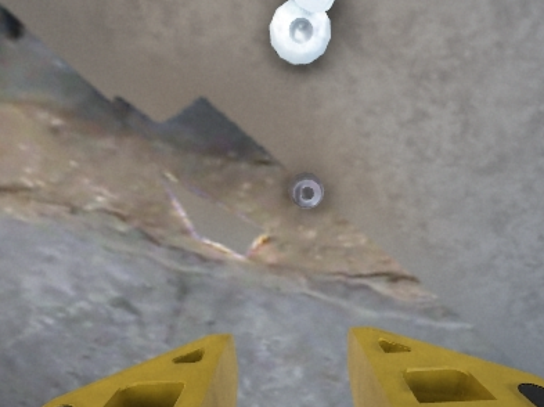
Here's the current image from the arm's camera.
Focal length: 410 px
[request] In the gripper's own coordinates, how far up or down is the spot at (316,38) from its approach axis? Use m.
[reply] For the arm to point straight at the spot at (316,38), its up/down shift in the gripper's own frame is 0.06 metres up.
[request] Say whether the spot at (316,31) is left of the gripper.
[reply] Nope.
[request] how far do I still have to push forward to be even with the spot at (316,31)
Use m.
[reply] The fingertips would draw level with the spot at (316,31) after a forward move of 0.09 metres.
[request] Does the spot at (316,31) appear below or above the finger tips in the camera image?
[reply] In the camera image, the spot at (316,31) is above the finger tips.
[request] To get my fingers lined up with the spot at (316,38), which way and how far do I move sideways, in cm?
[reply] The horizontal offset in the image from the tool tip to the spot at (316,38) is 1 centimetre right.
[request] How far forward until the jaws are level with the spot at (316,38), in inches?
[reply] Along the tool axis, the spot at (316,38) sits beyond the tool tip by 3 inches.
